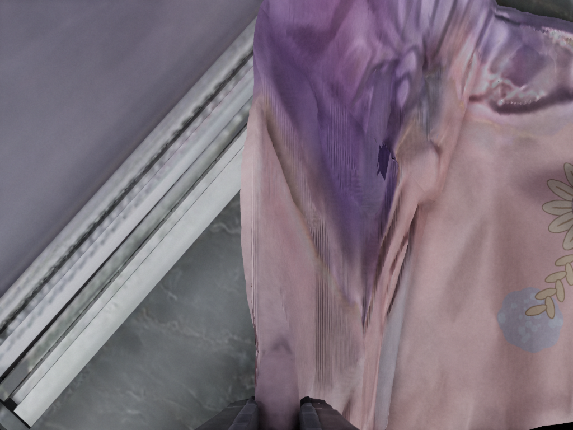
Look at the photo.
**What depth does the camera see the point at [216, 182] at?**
13.5 inches

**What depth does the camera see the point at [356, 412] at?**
7.5 inches

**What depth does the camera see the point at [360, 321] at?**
7.7 inches

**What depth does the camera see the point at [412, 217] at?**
11.3 inches

